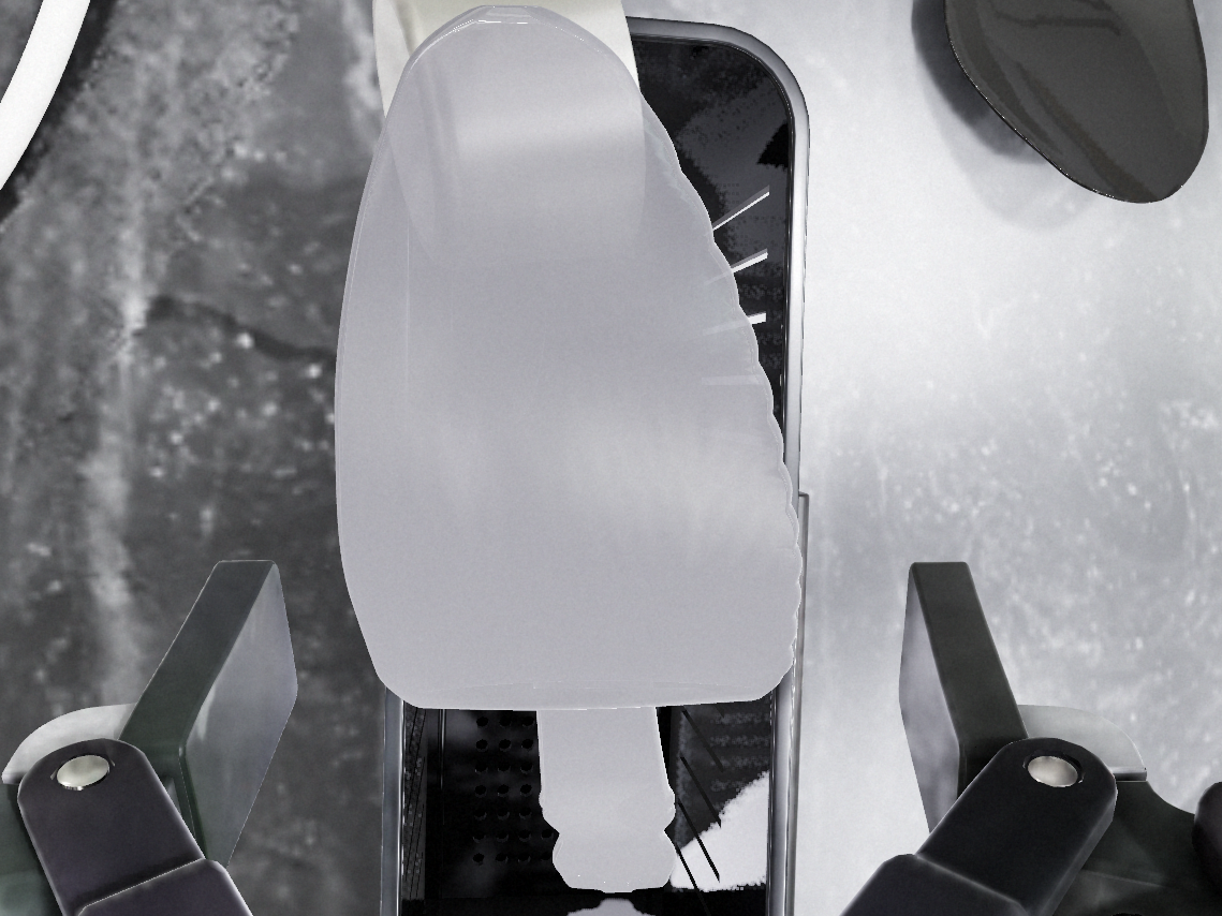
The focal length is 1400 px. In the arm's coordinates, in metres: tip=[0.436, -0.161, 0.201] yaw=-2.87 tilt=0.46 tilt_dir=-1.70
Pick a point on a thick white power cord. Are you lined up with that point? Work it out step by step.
Thick white power cord: at (33, 74)
Going straight down, the gripper lands at: (531, 509)
Offset right in the picture ≈ -0.099 m
Offset up in the picture ≈ 0.090 m
Picture right, in the arm's axes = (cos(yaw), sin(yaw)) = (cos(-2.87), sin(-2.87)) = (-0.963, -0.268)
Picture up, in the arm's axes = (-sin(yaw), cos(yaw)) = (0.268, -0.963)
Move = offset right * picture right + offset up * picture up = -0.099 * (-0.963, -0.268) + 0.090 * (0.268, -0.963) = (0.119, -0.060) m
Goal = tip + move = (0.436, -0.161) + (0.119, -0.060) = (0.555, -0.221) m
Length of the move = sqrt(0.119^2 + (-0.060)^2) = 0.133 m
Lined up (within 0.02 m)? 0.133 >= 0.02, so no
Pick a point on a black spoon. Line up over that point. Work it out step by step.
Black spoon: at (1113, 62)
Going straight down, the gripper lands at: (531, 509)
Offset right in the picture ≈ 0.134 m
Offset up in the picture ≈ 0.101 m
Picture right, in the arm's axes = (cos(yaw), sin(yaw)) = (cos(-2.87), sin(-2.87)) = (-0.963, -0.268)
Picture up, in the arm's axes = (-sin(yaw), cos(yaw)) = (0.268, -0.963)
Move = offset right * picture right + offset up * picture up = 0.134 * (-0.963, -0.268) + 0.101 * (0.268, -0.963) = (-0.102, -0.133) m
Goal = tip + move = (0.436, -0.161) + (-0.102, -0.133) = (0.334, -0.294) m
Length of the move = sqrt((-0.102)^2 + (-0.133)^2) = 0.168 m
Lined up already (within 0.02 m)? 0.168 >= 0.02, so no
